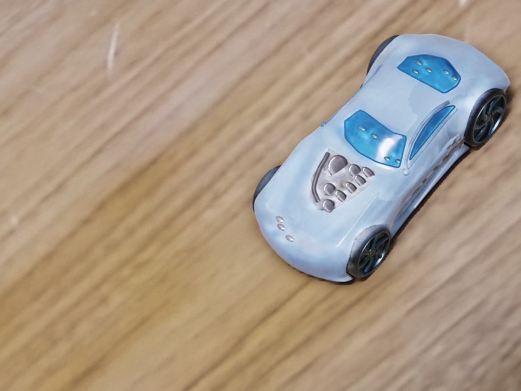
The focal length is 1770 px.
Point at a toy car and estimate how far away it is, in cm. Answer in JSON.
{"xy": [358, 182], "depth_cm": 42.9}
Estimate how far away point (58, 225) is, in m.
0.463
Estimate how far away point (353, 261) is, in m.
0.426
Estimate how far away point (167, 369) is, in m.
0.433
